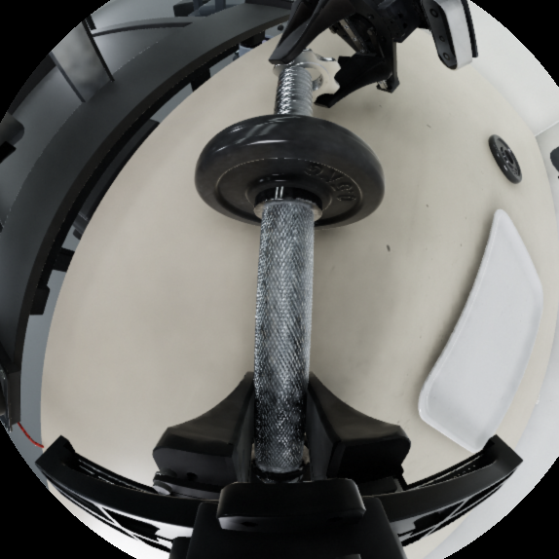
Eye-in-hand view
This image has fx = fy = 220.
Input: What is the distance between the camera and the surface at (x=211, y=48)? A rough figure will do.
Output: 13 cm
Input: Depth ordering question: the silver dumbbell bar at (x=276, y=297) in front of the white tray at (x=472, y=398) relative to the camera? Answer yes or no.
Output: yes
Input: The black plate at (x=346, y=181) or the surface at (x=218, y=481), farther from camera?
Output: the black plate at (x=346, y=181)
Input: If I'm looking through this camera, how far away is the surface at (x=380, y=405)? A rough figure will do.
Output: 15 cm
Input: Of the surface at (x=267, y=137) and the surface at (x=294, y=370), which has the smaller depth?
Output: the surface at (x=267, y=137)
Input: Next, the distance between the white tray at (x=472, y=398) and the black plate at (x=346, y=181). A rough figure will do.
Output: 25 cm
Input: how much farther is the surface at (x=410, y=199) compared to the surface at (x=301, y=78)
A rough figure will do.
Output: 6 cm
